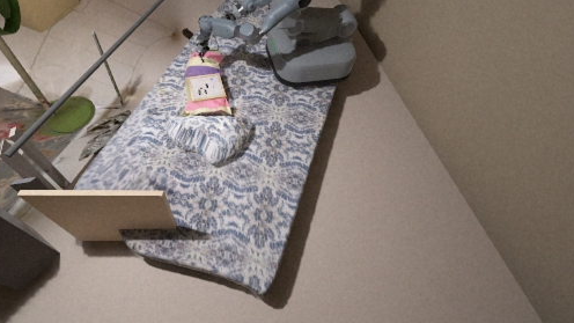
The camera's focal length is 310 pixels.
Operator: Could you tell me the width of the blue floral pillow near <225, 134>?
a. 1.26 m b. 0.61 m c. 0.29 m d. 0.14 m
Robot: c. 0.29 m
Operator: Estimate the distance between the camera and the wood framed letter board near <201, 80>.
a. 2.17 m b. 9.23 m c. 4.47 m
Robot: a. 2.17 m
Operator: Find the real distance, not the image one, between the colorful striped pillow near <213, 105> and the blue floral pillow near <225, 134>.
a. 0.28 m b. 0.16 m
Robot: a. 0.28 m
